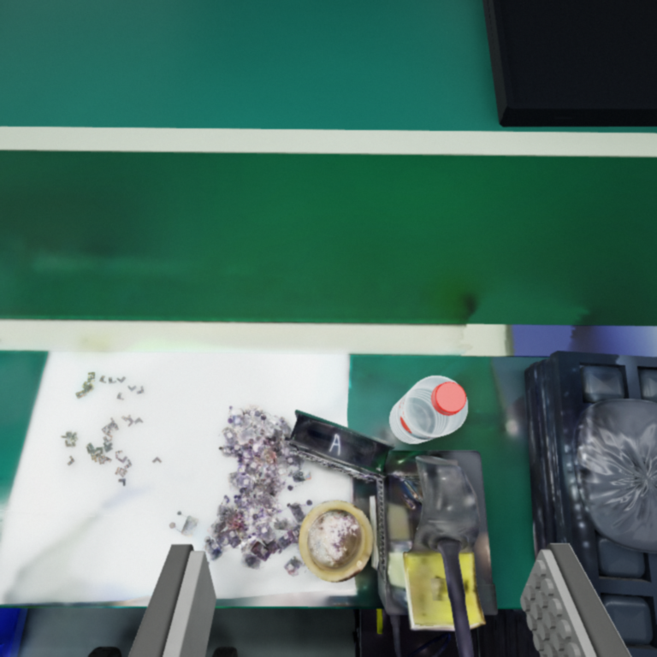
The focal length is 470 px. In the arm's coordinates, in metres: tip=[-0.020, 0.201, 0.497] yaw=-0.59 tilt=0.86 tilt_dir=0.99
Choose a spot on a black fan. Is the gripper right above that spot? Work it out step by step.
Black fan: pixel (316, 443)
Going straight down, the gripper lands at: (335, 481)
Error right in the image ≈ -0.022 m
Error up in the image ≈ 0.044 m
Image right, in the arm's axes = (cos(yaw), sin(yaw)) = (cos(-0.59), sin(-0.59)) = (0.831, -0.556)
Image up, in the arm's axes = (-sin(yaw), cos(yaw)) = (0.556, 0.831)
Move = error right × image right + error up × image up = -0.022 × (0.831, -0.556) + 0.044 × (0.556, 0.831) = (0.006, 0.049) m
Target = tip + move = (-0.020, 0.201) + (0.006, 0.049) = (-0.014, 0.250) m
Distance to move = √(0.006² + 0.049²) = 0.049 m
Lined up (within 0.02 m)? 0.049 ≥ 0.02, so no
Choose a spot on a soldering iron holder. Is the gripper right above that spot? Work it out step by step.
Soldering iron holder: pixel (446, 493)
Going straight down, the gripper lands at: (335, 481)
Error right in the image ≈ 0.116 m
Error up in the image ≈ -0.008 m
Image right, in the arm's axes = (cos(yaw), sin(yaw)) = (cos(-0.59), sin(-0.59)) = (0.831, -0.556)
Image up, in the arm's axes = (-sin(yaw), cos(yaw)) = (0.556, 0.831)
Move = error right × image right + error up × image up = 0.116 × (0.831, -0.556) + (-0.008) × (0.556, 0.831) = (0.092, -0.071) m
Target = tip + move = (-0.020, 0.201) + (0.092, -0.071) = (0.072, 0.130) m
Distance to move = √(0.092² + (-0.071)²) = 0.116 m
Lined up (within 0.02 m)? 0.116 ≥ 0.02, so no
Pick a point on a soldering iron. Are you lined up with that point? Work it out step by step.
Soldering iron: pixel (464, 648)
Going straight down, the gripper lands at: (335, 481)
Error right in the image ≈ 0.113 m
Error up in the image ≈ -0.136 m
Image right, in the arm's axes = (cos(yaw), sin(yaw)) = (cos(-0.59), sin(-0.59)) = (0.831, -0.556)
Image up, in the arm's axes = (-sin(yaw), cos(yaw)) = (0.556, 0.831)
Move = error right × image right + error up × image up = 0.113 × (0.831, -0.556) + (-0.136) × (0.556, 0.831) = (0.018, -0.176) m
Target = tip + move = (-0.020, 0.201) + (0.018, -0.176) = (-0.002, 0.025) m
Distance to move = √(0.018² + (-0.176)²) = 0.177 m
Lined up (within 0.02 m)? 0.177 ≥ 0.02, so no
